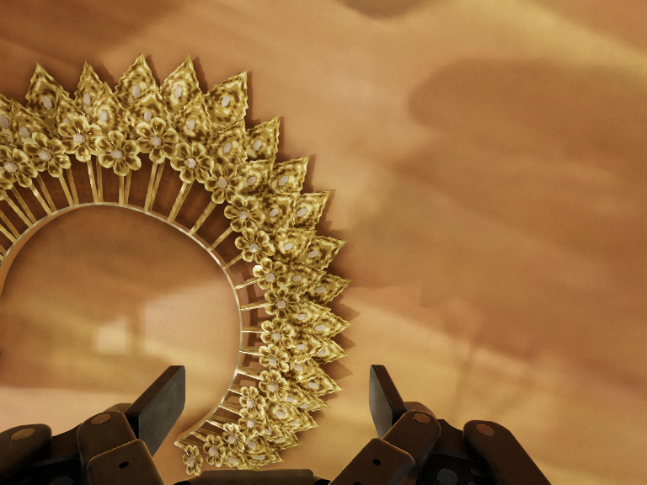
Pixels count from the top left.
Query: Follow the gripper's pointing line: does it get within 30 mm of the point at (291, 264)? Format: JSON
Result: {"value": false}
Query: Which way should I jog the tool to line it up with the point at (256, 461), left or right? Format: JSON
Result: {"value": "left"}
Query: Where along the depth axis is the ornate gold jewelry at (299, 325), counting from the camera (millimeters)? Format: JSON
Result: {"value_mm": 205}
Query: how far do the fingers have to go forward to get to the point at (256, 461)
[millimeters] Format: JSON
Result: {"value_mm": 67}
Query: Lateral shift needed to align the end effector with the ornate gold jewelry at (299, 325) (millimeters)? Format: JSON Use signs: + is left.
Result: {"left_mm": -8}
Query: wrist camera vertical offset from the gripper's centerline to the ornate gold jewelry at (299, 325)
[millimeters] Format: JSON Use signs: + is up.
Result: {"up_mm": 7}
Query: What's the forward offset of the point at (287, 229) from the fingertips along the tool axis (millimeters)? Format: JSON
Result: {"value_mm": 42}
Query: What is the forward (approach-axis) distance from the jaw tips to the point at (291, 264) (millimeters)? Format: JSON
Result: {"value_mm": 48}
